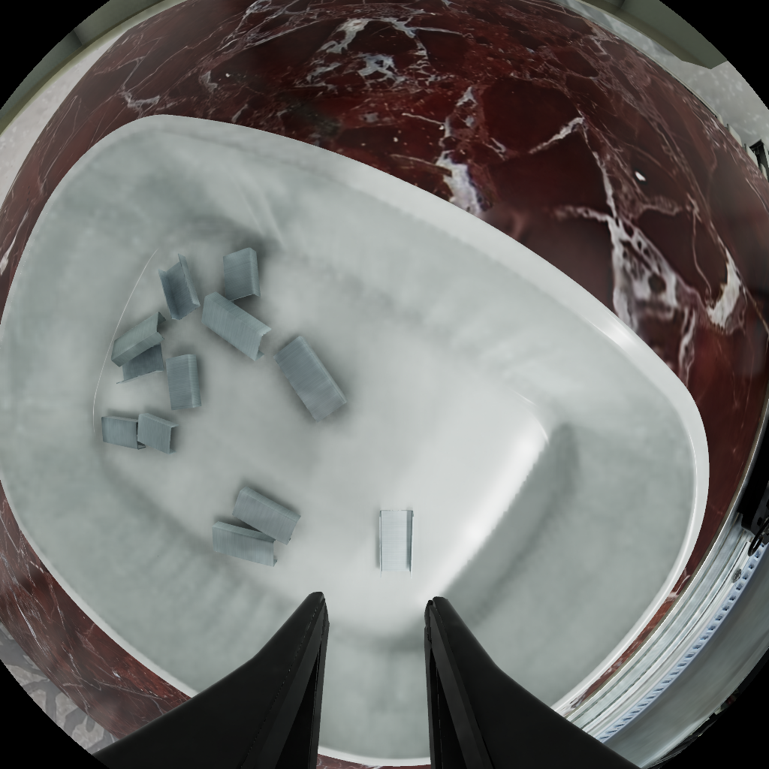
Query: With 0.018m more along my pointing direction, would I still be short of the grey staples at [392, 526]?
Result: yes
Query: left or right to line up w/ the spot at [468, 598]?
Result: right
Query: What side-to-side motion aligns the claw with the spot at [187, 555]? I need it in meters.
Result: 0.089m left
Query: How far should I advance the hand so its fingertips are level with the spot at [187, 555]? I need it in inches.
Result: 1.4in
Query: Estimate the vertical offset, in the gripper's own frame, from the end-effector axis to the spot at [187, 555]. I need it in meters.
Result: 0.023m down
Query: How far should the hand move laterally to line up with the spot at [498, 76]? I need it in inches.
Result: 2.6in right
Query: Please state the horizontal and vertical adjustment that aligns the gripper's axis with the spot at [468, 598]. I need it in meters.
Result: 0.041m right / 0.041m down
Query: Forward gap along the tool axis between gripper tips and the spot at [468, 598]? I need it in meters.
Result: 0.037m
